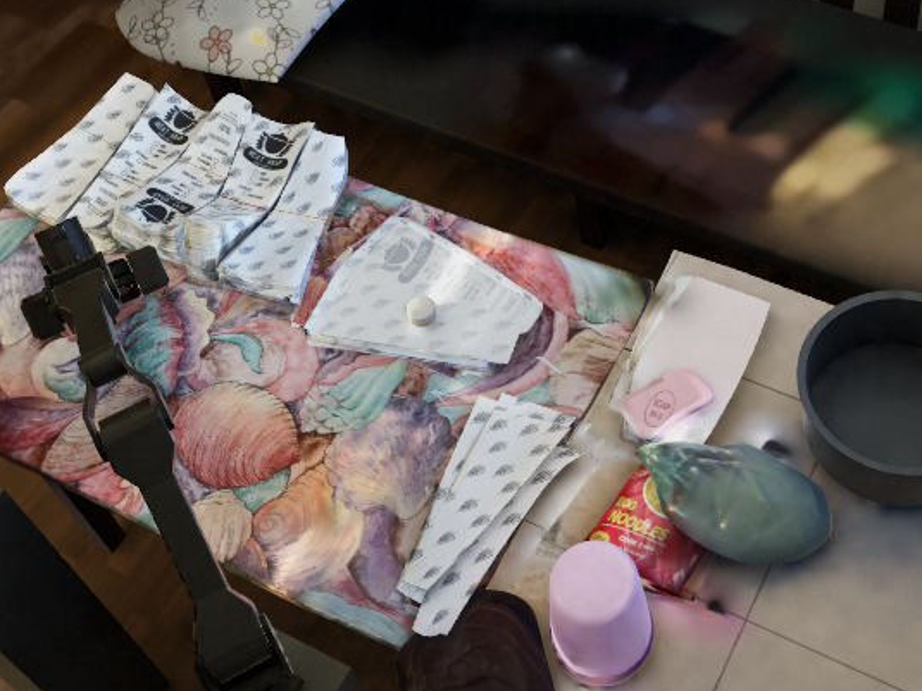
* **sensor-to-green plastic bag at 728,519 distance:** 165 cm
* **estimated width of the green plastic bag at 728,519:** 14 cm
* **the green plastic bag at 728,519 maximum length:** 25 cm
